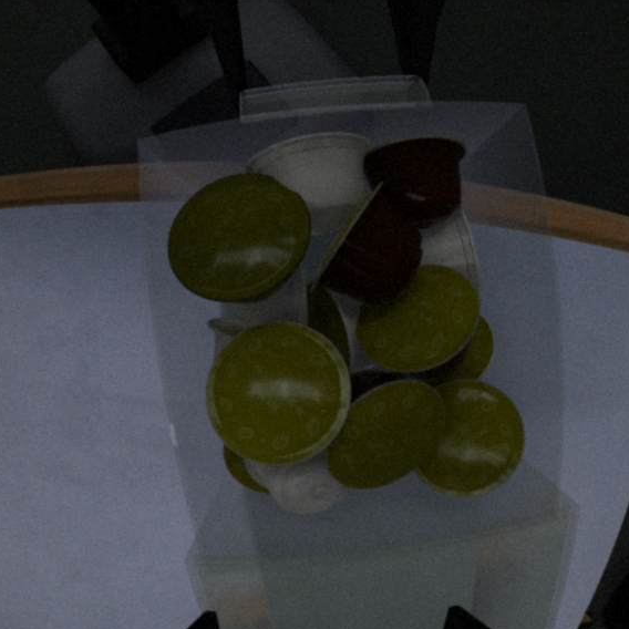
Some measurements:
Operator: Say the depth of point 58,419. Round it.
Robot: 24 centimeters
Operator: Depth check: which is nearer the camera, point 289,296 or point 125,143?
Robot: point 289,296
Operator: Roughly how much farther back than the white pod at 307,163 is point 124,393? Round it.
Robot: 9 centimeters
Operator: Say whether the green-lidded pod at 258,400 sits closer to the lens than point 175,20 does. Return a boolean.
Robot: true
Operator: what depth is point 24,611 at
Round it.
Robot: 25 centimeters
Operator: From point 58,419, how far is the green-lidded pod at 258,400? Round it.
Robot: 18 centimeters
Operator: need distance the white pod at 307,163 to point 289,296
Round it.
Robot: 6 centimeters
